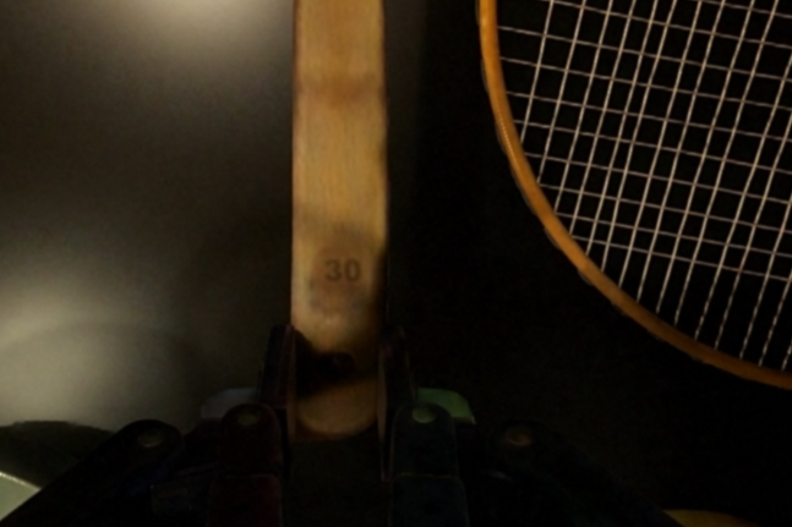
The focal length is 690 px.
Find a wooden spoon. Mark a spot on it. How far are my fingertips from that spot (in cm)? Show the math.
Where the fingertips would meet: at (337, 353), depth: about 18.4 cm
Wooden spoon: at (349, 49), depth: about 15.5 cm
Forward = object depth - fingertip depth = 15.5 - 18.4 = -2.9 cm
Right of the fingertips: about 0.3 cm
Down from the fingertips: about -7.1 cm
Distance = sqrt(forward^2 + right^2 + down^2) = sqrt((-2.9)^2 + 0.3^2 + (-7.1)^2) = 7.7 cm
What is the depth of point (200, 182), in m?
0.27
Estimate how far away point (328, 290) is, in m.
0.17
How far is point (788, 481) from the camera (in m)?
0.28
